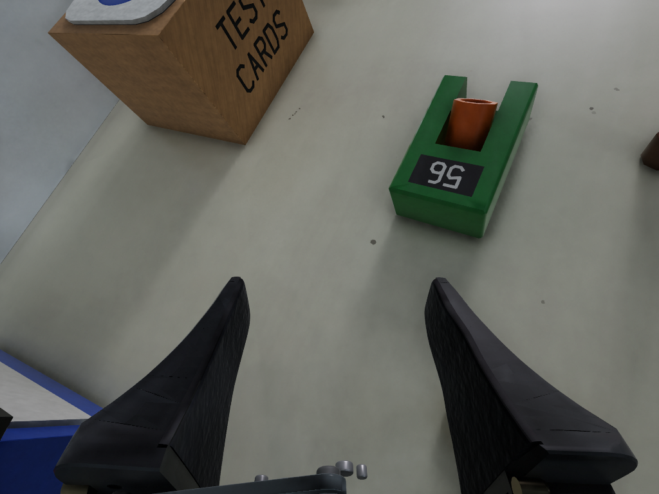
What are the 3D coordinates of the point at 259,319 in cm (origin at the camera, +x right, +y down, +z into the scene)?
(-4.7, 4.8, 22.8)

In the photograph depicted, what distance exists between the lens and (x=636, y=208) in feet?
0.603

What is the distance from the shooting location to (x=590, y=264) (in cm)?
18.0

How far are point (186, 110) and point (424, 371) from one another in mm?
273

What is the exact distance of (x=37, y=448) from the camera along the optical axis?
0.169m

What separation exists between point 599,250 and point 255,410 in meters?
0.212

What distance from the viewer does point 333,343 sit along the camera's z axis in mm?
206

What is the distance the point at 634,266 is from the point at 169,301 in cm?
29.0

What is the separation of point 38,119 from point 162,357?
289 mm

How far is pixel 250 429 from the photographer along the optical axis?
0.658ft

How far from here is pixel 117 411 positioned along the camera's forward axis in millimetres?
78

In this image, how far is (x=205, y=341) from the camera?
0.333 feet

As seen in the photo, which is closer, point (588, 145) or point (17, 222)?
point (588, 145)

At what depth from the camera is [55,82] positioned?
0.347 m

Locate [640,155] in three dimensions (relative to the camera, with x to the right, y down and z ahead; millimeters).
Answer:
(176, -52, 194)

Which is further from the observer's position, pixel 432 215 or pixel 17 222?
pixel 17 222

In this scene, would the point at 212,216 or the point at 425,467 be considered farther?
the point at 212,216
